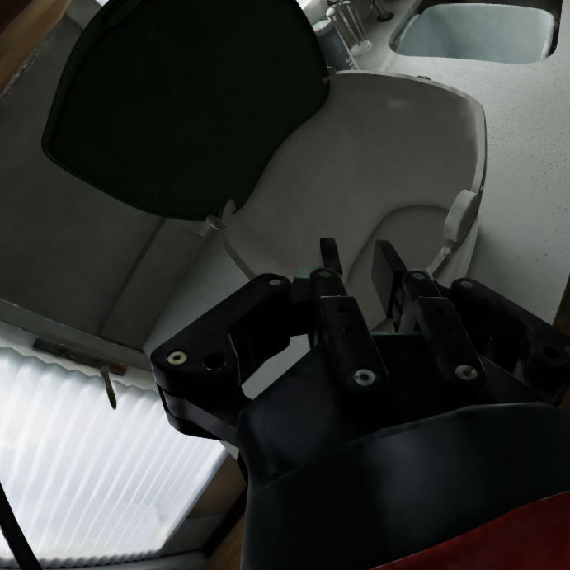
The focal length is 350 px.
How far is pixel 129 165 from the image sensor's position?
26.9cm

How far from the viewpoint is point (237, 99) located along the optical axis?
0.968 ft

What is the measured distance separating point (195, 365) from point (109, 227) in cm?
58.8

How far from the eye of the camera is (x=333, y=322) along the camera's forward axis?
3.65 inches

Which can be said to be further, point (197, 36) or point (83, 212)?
point (83, 212)

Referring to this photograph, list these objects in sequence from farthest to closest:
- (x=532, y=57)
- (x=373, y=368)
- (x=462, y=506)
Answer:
1. (x=532, y=57)
2. (x=373, y=368)
3. (x=462, y=506)

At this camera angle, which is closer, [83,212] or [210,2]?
[210,2]

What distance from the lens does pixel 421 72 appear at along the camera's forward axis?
573 millimetres

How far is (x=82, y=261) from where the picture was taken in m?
0.563

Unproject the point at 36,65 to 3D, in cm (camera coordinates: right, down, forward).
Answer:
(-38.8, -33.4, 37.1)

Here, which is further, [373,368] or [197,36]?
[197,36]

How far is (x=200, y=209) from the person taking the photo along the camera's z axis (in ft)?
1.043

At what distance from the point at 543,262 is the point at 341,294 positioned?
0.383 m

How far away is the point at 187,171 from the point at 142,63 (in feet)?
0.362

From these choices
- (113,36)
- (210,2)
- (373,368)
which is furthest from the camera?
(210,2)

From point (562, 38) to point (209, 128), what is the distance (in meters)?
0.715

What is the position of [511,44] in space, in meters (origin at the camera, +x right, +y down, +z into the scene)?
(0.607, -0.639, 0.640)

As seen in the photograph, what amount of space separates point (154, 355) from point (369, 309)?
0.402 meters

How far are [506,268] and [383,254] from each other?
324 millimetres

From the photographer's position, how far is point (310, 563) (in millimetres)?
33

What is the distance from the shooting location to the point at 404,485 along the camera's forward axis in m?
0.035

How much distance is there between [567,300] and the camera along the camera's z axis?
37.2 cm

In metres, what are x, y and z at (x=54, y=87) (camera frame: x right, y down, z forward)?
(-0.368, -0.308, 0.407)
